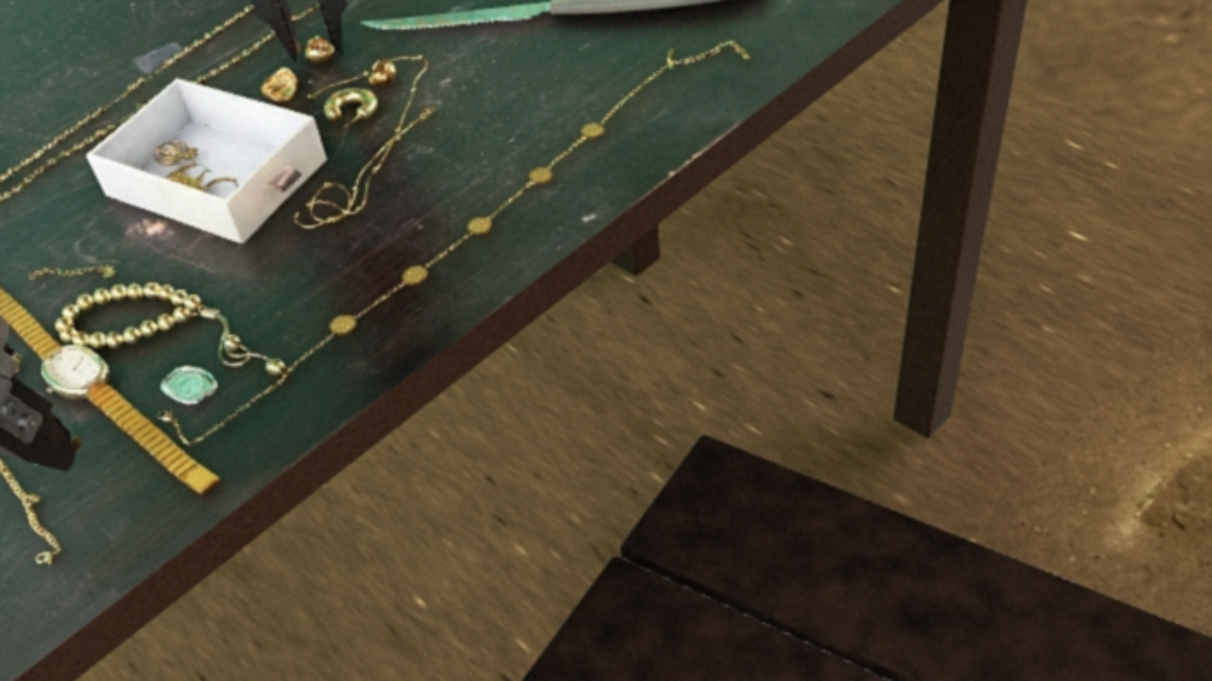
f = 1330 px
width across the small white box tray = 9.0 cm
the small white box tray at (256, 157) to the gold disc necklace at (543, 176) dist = 14.2 cm
